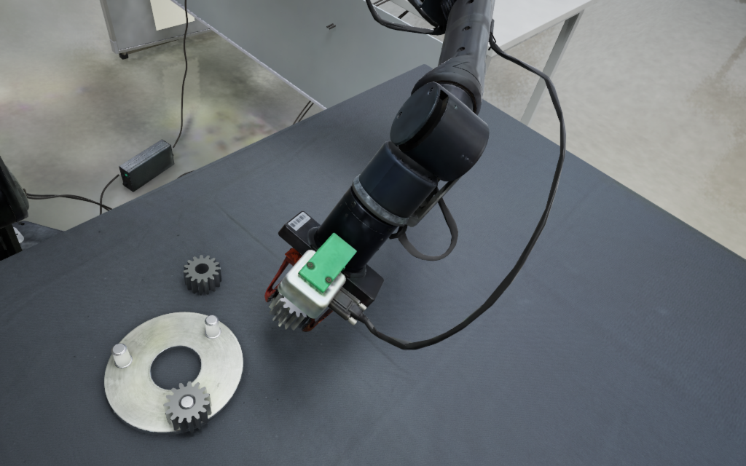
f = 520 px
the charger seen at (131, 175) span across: 10.5 cm.
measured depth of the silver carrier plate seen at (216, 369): 54.9 cm.
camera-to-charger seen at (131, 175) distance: 184.9 cm.
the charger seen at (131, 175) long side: 21.1 cm.
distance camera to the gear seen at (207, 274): 60.7 cm.
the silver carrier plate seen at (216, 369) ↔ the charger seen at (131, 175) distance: 151.7 cm.
